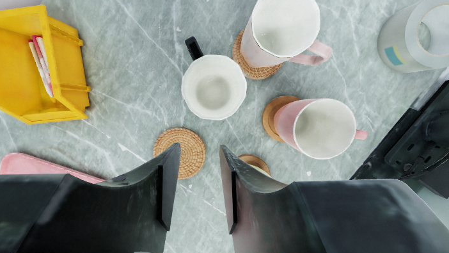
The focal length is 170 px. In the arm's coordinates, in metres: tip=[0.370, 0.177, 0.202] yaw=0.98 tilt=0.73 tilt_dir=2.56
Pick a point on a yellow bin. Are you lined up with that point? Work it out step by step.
Yellow bin: pixel (2, 38)
Where the gripper would land if it went straight down: (205, 118)
Gap right in the picture: about -0.344 m
Gap up in the picture: about 0.151 m
Picture right, in the arm's axes = (cos(yaw), sin(yaw)) = (cos(0.98), sin(0.98)) = (0.557, 0.830)
Picture up, in the arm's axes = (-sin(yaw), cos(yaw)) = (-0.830, 0.557)
Move = gap right * picture right + gap up * picture up = -0.344 * (0.557, 0.830) + 0.151 * (-0.830, 0.557) = (-0.317, -0.201) m
Goal = tip + move = (0.370, 0.177) + (-0.317, -0.201) = (0.053, -0.024) m
Distance to move = sqrt((-0.317)^2 + (-0.201)^2) = 0.375 m
Lined up (within 0.02 m)? 0.375 >= 0.02, so no
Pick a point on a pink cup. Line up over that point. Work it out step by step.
Pink cup: pixel (309, 127)
Where the gripper would land if it went straight down: (205, 118)
Gap right in the picture: about 0.191 m
Gap up in the picture: about -0.017 m
Picture right, in the arm's axes = (cos(yaw), sin(yaw)) = (cos(0.98), sin(0.98)) = (0.557, 0.830)
Picture up, in the arm's axes = (-sin(yaw), cos(yaw)) = (-0.830, 0.557)
Move = gap right * picture right + gap up * picture up = 0.191 * (0.557, 0.830) + (-0.017) * (-0.830, 0.557) = (0.120, 0.149) m
Goal = tip + move = (0.370, 0.177) + (0.120, 0.149) = (0.490, 0.326) m
Distance to move = sqrt(0.120^2 + 0.149^2) = 0.191 m
Lined up to begin with (within 0.02 m)? 0.191 >= 0.02, so no
